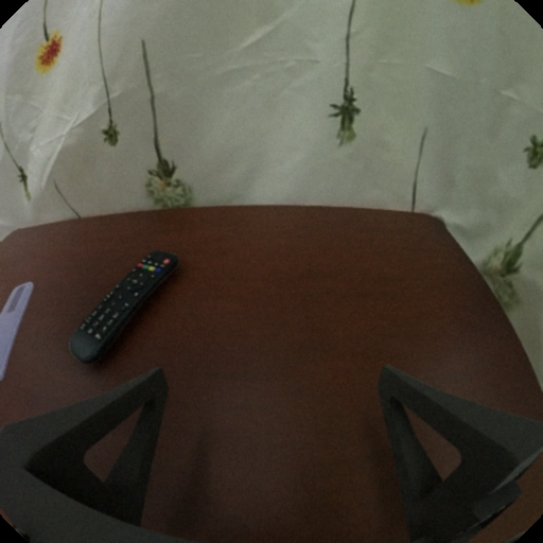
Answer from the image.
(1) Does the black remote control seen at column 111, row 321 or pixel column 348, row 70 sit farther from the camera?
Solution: pixel column 348, row 70
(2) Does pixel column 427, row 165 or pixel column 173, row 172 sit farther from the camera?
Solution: pixel column 173, row 172
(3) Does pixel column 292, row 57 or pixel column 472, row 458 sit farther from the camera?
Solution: pixel column 292, row 57
